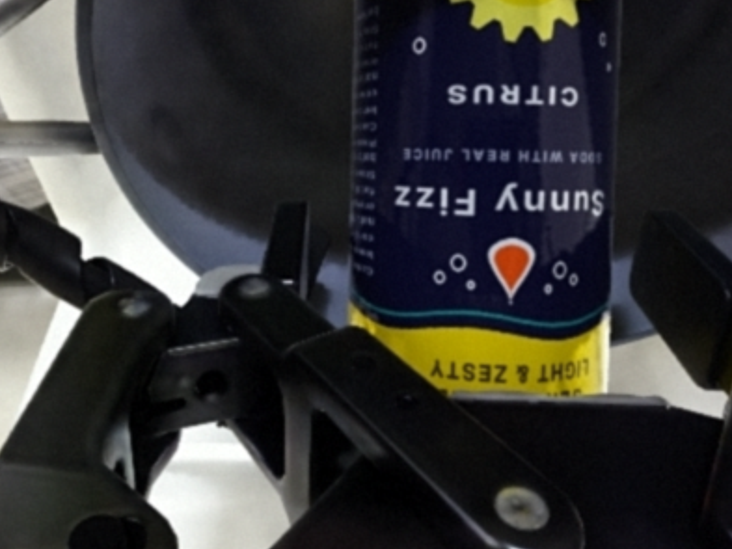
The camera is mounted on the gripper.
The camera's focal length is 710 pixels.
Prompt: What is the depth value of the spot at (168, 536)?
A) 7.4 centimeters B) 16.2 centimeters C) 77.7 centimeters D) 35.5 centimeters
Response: A)

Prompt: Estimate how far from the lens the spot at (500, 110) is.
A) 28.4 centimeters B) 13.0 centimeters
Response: B)

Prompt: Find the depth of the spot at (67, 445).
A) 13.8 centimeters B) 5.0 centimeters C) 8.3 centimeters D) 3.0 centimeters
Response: C)

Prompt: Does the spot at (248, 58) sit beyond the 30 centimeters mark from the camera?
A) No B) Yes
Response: A)

